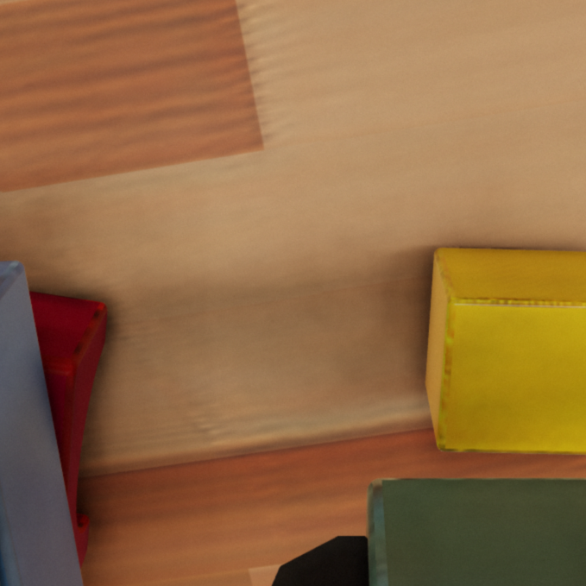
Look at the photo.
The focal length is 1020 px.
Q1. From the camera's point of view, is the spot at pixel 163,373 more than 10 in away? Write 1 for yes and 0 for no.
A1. 0

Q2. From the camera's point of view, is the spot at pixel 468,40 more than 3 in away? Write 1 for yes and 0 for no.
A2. 1

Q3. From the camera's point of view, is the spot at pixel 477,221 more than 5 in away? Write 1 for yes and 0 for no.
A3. 1

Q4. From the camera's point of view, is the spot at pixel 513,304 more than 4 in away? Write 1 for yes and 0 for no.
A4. 1

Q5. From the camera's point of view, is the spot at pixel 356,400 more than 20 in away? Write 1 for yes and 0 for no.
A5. 0

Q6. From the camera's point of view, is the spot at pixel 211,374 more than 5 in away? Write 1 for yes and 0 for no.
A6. 1

